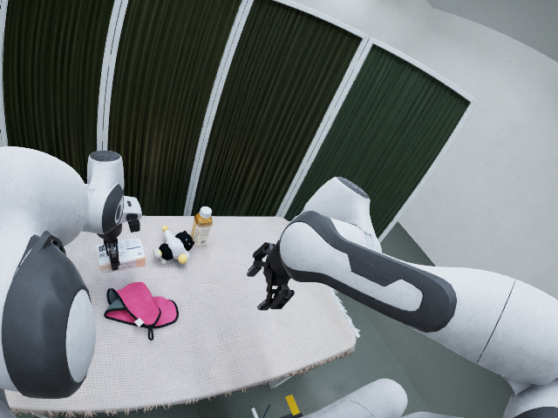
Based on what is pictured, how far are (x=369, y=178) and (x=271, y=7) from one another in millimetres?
927

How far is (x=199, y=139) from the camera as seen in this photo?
4.352 feet

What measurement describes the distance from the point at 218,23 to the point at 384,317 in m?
2.343

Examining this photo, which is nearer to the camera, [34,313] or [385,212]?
[34,313]

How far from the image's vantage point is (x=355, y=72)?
3.576 ft

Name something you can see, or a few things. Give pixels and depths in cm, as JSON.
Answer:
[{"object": "pink cloth", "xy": [124, 310], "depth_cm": 68.0}]

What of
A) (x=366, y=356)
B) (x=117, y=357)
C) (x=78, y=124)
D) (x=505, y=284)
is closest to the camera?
(x=505, y=284)

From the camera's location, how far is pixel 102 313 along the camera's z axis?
2.120 ft

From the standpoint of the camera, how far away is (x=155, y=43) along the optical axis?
2.733 ft

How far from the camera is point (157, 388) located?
557 millimetres

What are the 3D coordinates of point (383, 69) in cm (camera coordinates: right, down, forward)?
(46.4, -62.3, 103.7)

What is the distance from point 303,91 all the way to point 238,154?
47.1cm

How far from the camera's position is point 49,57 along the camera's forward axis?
1.954 ft

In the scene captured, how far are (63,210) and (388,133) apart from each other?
1.228m

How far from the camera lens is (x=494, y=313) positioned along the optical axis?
19.9 cm

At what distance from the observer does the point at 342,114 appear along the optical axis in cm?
120.7

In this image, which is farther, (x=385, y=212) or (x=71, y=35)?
(x=385, y=212)

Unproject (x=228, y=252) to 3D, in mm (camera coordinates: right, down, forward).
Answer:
(-197, 173, 1044)
